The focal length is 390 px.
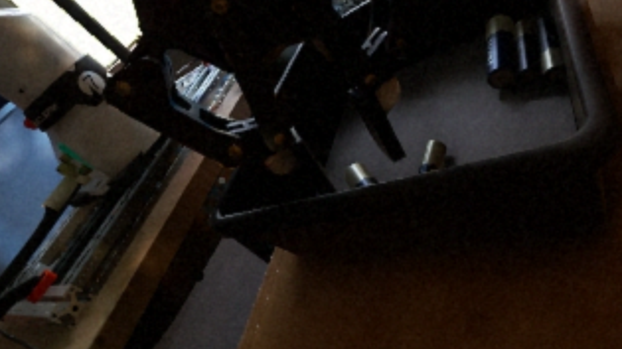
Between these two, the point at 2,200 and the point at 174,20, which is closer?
the point at 174,20

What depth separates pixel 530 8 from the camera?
0.692 feet

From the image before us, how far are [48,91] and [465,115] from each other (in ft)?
1.663

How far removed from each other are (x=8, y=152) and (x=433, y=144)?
2.754 feet

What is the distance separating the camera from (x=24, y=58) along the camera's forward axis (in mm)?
469

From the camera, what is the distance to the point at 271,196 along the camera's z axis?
221 millimetres

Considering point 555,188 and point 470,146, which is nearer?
point 555,188

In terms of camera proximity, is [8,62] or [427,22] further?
[8,62]

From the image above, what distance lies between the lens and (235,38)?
0.137 m

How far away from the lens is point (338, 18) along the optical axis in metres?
0.141

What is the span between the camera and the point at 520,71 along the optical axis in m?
0.177

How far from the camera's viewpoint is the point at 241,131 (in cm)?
16.3

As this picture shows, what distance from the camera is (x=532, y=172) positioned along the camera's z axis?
0.099 metres

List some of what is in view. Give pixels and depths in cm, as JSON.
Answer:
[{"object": "battery", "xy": [528, 68], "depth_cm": 17.3}]

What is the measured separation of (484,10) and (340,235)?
0.160 meters

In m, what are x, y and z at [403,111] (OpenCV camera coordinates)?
(0.058, -0.040, 0.234)

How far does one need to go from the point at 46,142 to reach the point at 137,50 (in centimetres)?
80.0

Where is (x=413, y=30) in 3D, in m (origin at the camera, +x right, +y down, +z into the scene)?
(0.043, -0.060, 0.153)
